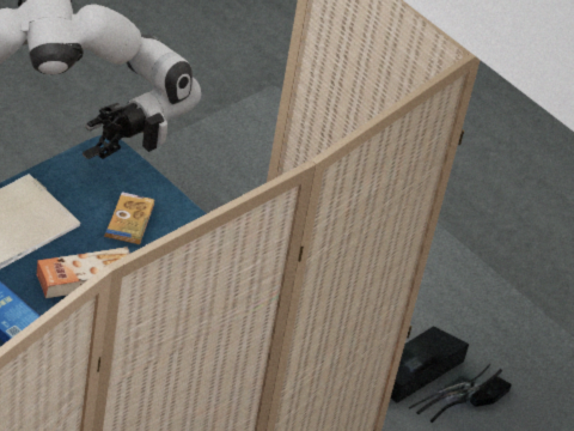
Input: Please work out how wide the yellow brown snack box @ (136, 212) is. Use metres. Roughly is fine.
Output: Around 0.1 meters.
